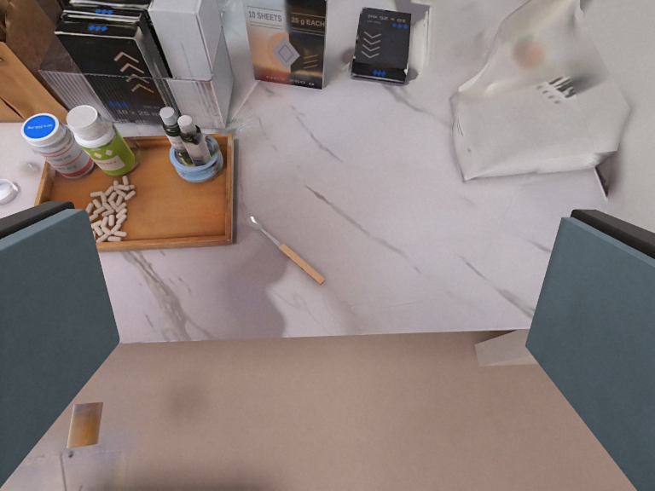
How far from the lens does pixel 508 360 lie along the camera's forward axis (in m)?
1.035

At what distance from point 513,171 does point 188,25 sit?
21.30 inches

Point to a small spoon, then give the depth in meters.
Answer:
(256,222), 0.558 meters

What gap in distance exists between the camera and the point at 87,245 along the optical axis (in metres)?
0.063

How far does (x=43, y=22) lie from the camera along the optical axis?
1.837 ft

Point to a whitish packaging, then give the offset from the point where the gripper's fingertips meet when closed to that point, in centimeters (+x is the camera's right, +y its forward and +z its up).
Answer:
(528,89), offset (29.9, 47.0, 24.0)

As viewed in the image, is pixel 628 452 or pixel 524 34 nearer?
pixel 628 452

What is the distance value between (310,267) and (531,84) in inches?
16.69

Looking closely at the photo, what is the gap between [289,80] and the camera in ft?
2.180

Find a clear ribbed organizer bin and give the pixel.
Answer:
(199, 95)

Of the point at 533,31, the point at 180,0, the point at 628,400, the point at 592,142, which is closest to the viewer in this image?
the point at 628,400

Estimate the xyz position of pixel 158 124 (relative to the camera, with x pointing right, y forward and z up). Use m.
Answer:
(-0.289, 0.620, 0.208)

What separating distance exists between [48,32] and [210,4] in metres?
0.275

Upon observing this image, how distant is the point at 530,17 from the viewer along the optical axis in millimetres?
544

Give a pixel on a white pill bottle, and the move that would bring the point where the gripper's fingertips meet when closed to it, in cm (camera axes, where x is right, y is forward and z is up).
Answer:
(81, 164), offset (-37.2, 48.0, 13.0)

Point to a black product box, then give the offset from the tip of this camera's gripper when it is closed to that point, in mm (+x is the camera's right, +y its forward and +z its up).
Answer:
[103, 54], offset (-305, 427, 269)

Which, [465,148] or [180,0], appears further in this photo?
[465,148]

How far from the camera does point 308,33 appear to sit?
574 millimetres

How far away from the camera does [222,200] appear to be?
1.854ft

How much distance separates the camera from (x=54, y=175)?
0.564 meters

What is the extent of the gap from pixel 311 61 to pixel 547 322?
64.7 centimetres

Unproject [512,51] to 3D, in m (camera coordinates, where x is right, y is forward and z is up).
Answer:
(0.275, 0.538, 0.287)
